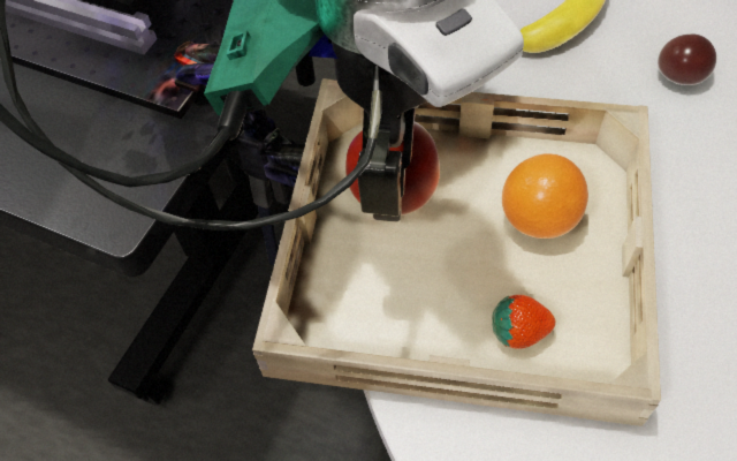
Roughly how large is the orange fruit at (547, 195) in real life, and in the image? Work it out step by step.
Actual size ~ 7.1 cm
Endpoints: (502, 195), (588, 195)
Size in pixels = 588 - 502 = 86 px
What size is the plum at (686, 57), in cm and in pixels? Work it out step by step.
Actual size ~ 4.8 cm
Endpoints: (686, 34), (686, 84)
Size in pixels = 84 - 34 = 50 px
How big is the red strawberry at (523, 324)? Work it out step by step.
Actual size ~ 4.3 cm
Endpoints: (499, 301), (539, 340)
Size in pixels = sqrt((539 - 499)**2 + (340 - 301)**2) = 56 px
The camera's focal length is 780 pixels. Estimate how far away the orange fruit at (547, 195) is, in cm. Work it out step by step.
Depth = focal length * actual size / size in pixels = 780 * 7.1 / 86 = 64.4 cm
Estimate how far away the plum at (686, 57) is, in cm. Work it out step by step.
Depth = focal length * actual size / size in pixels = 780 * 4.8 / 50 = 74.9 cm
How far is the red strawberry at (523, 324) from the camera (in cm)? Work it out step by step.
Depth = focal length * actual size / size in pixels = 780 * 4.3 / 56 = 59.9 cm
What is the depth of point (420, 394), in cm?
61.0
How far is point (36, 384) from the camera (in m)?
1.44
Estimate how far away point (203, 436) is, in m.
1.38
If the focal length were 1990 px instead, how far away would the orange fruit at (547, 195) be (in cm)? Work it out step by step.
Depth = focal length * actual size / size in pixels = 1990 * 7.1 / 86 = 164.3 cm
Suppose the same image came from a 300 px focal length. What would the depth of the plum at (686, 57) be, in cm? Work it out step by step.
Depth = focal length * actual size / size in pixels = 300 * 4.8 / 50 = 28.8 cm
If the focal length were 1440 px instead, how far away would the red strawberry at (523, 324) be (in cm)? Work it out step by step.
Depth = focal length * actual size / size in pixels = 1440 * 4.3 / 56 = 110.6 cm
